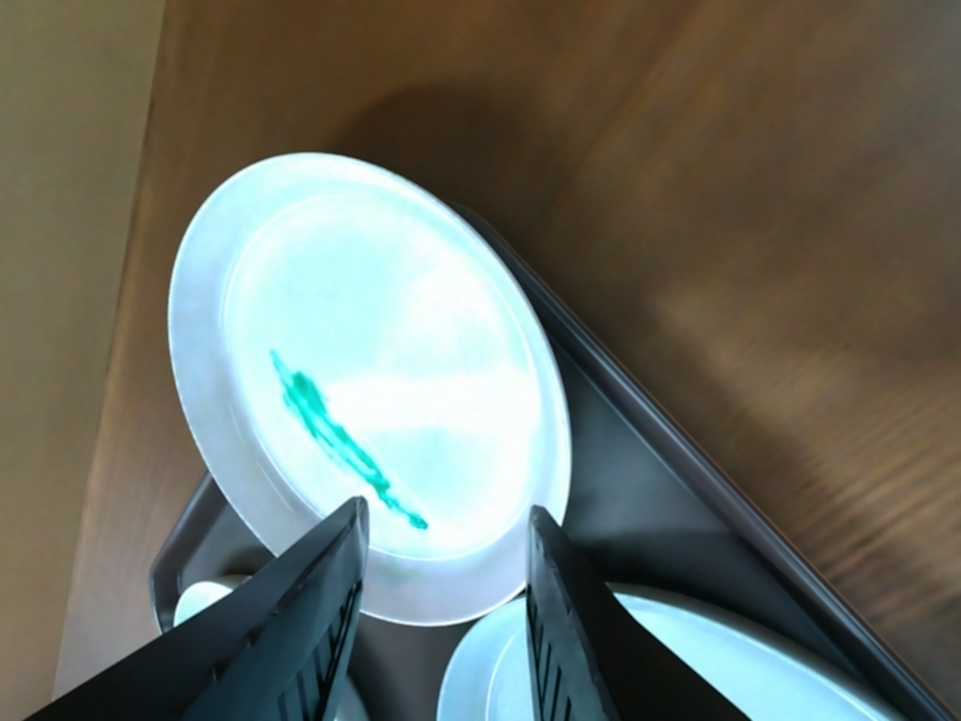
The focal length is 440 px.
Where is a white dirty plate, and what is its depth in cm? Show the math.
Pixel: (378, 344)
Edge pixels: (230, 177), (510, 598)
Size in pixels = sqrt((510 - 230)^2 + (598 - 177)^2) = 506 px
Real size: about 18.3 cm
Distance = focal length * real size / size in pixels = 440 * 18.3 / 506 = 15.9 cm
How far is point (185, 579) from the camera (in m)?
0.33
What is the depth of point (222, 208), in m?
0.17
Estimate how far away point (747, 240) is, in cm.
11.7
